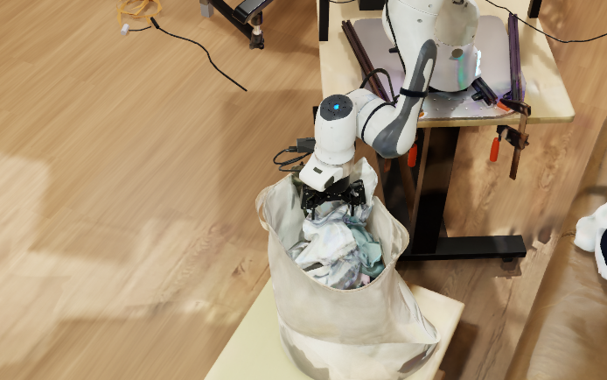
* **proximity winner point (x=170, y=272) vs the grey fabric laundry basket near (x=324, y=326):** The grey fabric laundry basket near (x=324, y=326)
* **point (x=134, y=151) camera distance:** 10 ft
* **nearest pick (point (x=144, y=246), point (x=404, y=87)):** Point (x=404, y=87)
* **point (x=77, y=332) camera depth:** 8 ft
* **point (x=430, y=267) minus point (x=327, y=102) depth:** 4 ft
